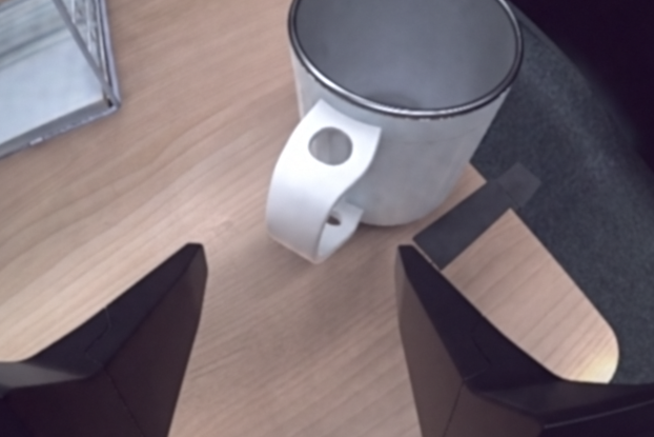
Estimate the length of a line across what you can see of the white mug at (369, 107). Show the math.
True span ≈ 6.9 cm
Opposite edges: (297, 100), (490, 121)
Span in the image = √((490 - 297)² + (121 - 100)²) = 194 px
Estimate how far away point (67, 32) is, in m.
0.27
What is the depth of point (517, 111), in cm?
108.0
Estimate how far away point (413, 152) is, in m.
0.15
